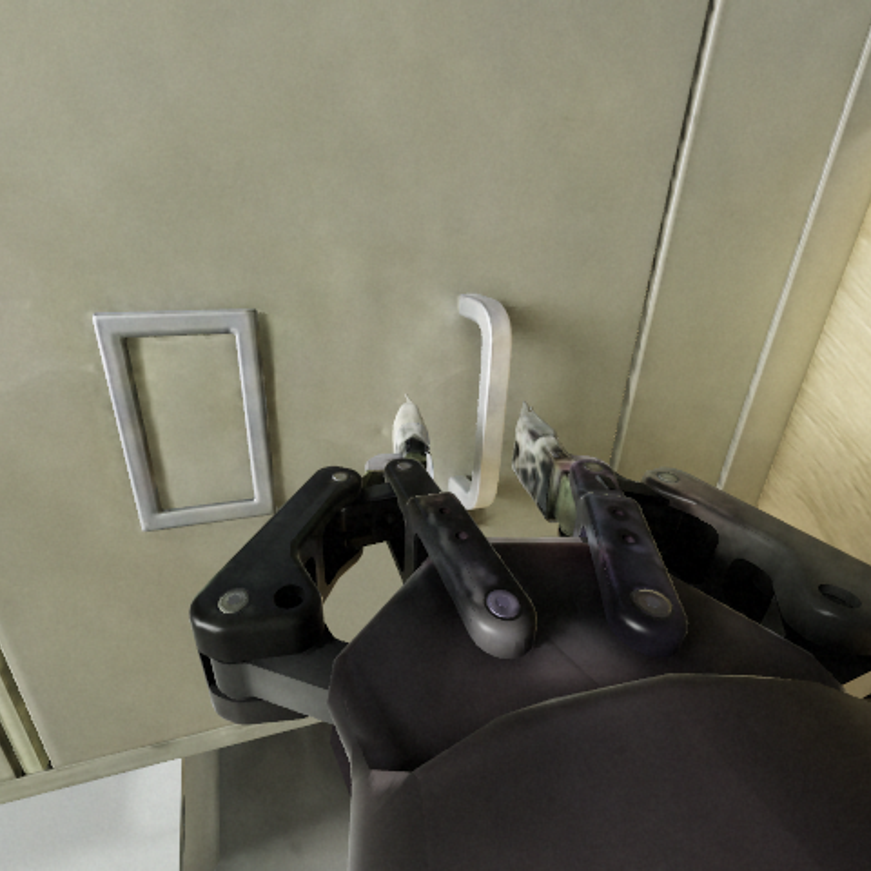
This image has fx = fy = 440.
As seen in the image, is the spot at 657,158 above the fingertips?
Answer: Yes.
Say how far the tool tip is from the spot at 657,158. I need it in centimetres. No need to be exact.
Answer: Around 14 centimetres, I'd say.
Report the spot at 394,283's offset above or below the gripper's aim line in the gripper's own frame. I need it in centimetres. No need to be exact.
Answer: In the gripper's frame, the vertical correction needed to align with the spot at 394,283 is 5 centimetres up.
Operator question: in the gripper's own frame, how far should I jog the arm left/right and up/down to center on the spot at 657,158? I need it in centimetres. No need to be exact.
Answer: Move 8 centimetres to the right and 10 centimetres up.
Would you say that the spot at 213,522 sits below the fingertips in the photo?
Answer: Yes.
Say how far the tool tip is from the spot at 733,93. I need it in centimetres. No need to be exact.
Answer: Around 18 centimetres, I'd say.
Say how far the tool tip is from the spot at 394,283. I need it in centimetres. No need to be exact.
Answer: Around 6 centimetres, I'd say.
